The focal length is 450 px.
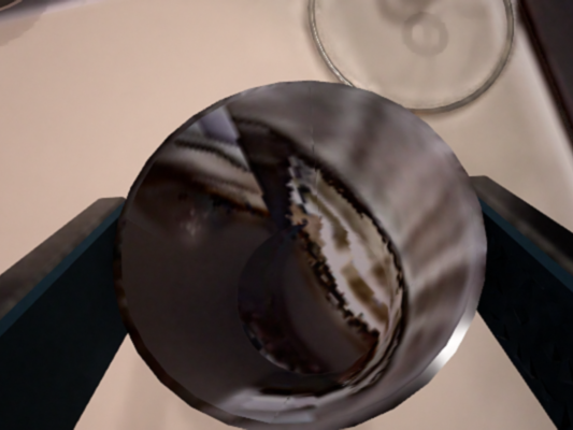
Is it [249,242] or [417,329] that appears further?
[249,242]

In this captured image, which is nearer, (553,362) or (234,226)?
(553,362)

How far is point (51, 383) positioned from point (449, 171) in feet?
0.222

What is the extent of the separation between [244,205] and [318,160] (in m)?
0.022

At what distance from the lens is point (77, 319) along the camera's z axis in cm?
6.5

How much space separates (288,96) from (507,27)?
15.2 cm

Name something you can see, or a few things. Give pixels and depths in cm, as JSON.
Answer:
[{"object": "medium cup", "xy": [331, 233], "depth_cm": 12.3}]

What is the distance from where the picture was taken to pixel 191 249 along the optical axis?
9.9 cm

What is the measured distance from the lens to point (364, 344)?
0.363 feet

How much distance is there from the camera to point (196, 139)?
0.089 metres

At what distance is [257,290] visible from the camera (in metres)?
0.120

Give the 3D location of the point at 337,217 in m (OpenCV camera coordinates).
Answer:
(0.014, 0.001, 0.120)

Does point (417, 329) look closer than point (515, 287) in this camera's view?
No

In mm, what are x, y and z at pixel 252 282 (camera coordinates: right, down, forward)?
(-9, 18, 121)

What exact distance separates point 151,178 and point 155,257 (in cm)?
1.5

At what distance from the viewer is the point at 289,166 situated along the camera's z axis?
0.345ft

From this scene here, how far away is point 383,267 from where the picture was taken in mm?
117

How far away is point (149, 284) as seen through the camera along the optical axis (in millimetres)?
83
